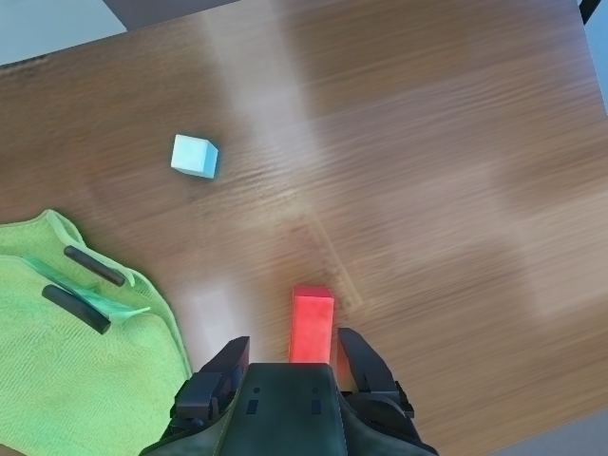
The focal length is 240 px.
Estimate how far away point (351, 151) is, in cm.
19.7
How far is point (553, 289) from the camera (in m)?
0.210
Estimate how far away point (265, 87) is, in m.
0.192
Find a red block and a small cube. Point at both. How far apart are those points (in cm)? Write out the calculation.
Red block: at (310, 343), depth ≈ 17.1 cm
Small cube: at (196, 152), depth ≈ 16.8 cm
Difference in the image plane ≈ 16.0 cm
Depth difference = 17.1 - 16.8 = 0.3 cm
Straight-line distance = √(difference in the image plane² + depth difference²) = √(16.0² + 0.3²) = 16.0 cm
